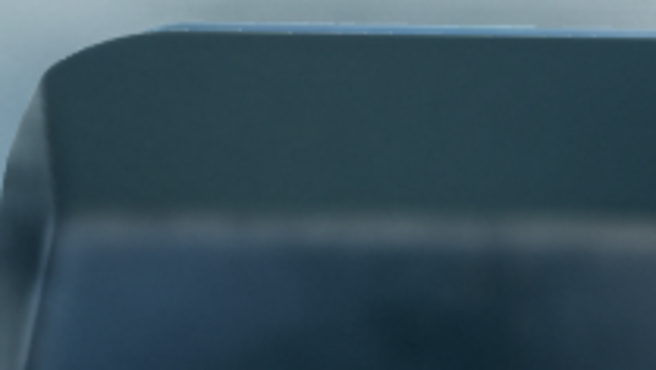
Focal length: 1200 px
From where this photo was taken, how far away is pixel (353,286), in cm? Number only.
9.7
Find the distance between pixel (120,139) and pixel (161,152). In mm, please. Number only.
4
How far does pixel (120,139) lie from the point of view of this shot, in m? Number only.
0.107
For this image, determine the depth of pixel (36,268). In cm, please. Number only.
10.3
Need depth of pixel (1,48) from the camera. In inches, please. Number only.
6.9
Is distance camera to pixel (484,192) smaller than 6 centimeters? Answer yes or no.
no
